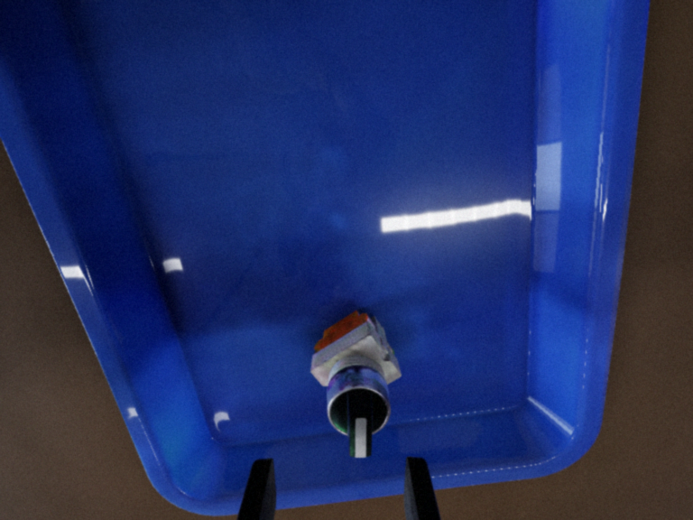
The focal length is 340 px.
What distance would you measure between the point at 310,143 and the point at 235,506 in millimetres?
216

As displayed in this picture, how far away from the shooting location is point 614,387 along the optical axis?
0.221m

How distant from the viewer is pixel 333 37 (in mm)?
156

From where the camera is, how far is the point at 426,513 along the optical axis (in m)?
0.092

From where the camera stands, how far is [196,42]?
0.510 ft

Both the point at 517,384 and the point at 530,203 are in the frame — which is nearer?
the point at 530,203

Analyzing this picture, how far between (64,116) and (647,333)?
13.25 inches

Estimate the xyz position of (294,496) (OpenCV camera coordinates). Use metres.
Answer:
(-0.031, 0.142, 0.202)

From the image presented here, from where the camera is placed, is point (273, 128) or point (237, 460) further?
point (237, 460)

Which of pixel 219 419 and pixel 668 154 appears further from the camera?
pixel 219 419

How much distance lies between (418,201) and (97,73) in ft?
0.549

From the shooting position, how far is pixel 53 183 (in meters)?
0.145

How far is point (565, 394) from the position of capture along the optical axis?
0.635 feet

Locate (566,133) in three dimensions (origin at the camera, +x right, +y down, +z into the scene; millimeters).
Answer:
(103, -59, 157)

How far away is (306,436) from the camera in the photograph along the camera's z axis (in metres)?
0.225

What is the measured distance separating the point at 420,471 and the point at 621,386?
0.197 m

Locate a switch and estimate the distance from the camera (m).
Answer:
[355, 381], 0.144 m

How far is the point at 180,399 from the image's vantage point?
205mm
